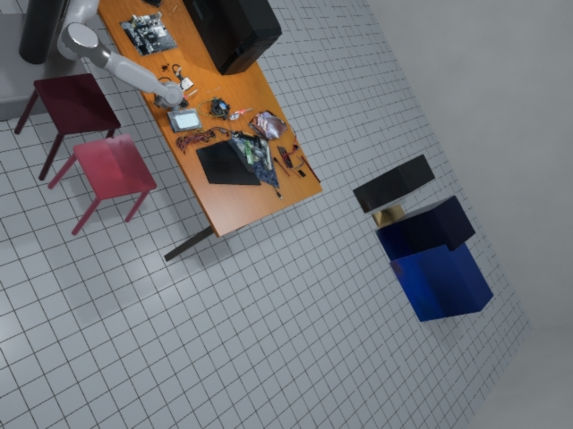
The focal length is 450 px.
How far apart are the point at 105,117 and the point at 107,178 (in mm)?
311

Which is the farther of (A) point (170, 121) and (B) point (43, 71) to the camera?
(B) point (43, 71)

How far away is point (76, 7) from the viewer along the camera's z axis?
1.53m

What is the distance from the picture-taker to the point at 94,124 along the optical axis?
2084 mm

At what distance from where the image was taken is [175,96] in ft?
5.54

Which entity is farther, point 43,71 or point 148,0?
point 43,71

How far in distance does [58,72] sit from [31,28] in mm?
303

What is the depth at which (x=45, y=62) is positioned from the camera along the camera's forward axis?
2320 mm

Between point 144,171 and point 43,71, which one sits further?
point 43,71

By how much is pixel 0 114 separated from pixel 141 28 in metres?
0.85

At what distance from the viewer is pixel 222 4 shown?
210.2 cm

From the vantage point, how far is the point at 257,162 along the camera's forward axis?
7.336 feet

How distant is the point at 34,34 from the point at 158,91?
912 millimetres

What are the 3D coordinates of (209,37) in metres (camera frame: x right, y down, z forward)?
(-0.380, -0.883, 2.234)

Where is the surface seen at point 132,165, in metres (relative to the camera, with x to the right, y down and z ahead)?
(-0.728, -0.231, 2.130)

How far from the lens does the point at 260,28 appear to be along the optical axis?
205.1cm

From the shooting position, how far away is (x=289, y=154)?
7.748 feet

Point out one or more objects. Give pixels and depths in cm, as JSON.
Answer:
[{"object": "silver hard drive", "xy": [187, 117], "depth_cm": 205.9}, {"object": "black rectangular sheet", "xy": [230, 160], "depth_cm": 214.0}, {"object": "dark maroon stool", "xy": [72, 112], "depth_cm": 204.1}, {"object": "blue motherboard", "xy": [260, 147], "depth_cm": 226.9}]
